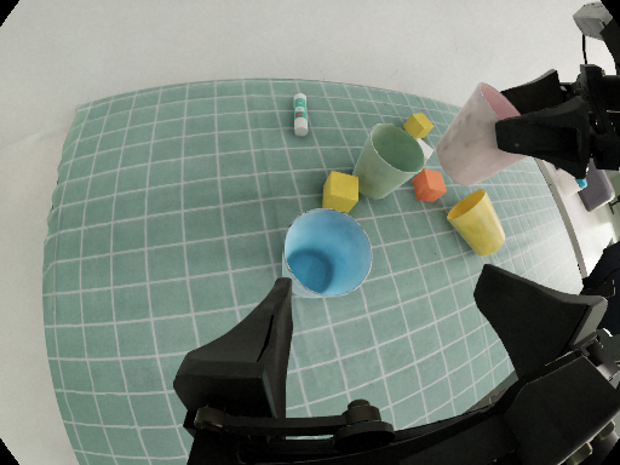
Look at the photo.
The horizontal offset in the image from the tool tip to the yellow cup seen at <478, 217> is nineteen centimetres right.
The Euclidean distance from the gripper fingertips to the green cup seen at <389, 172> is eighteen centimetres.
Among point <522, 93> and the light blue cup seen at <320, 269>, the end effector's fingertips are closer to the light blue cup seen at <320, 269>.
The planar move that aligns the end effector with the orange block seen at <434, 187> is fourteen centimetres right and one centimetre up.
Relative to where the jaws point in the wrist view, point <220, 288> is eight centimetres down.
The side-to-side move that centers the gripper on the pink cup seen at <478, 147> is nine centimetres right.
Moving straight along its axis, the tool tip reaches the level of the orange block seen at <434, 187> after twenty-three centimetres.
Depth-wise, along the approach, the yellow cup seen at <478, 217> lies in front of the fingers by nineteen centimetres.
